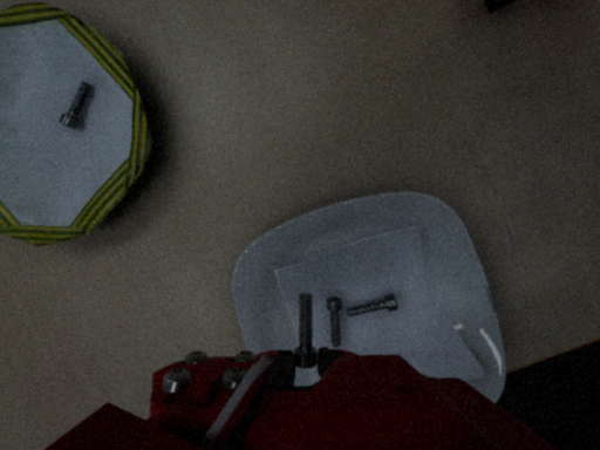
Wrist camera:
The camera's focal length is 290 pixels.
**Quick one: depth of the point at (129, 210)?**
21.2 centimetres

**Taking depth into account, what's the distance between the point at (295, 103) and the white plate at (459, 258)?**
14.0 centimetres

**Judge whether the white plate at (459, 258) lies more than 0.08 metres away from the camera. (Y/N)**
Y

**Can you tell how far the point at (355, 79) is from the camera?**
19.1 centimetres

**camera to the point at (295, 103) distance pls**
19.5 centimetres

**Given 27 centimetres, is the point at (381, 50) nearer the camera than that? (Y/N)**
Y

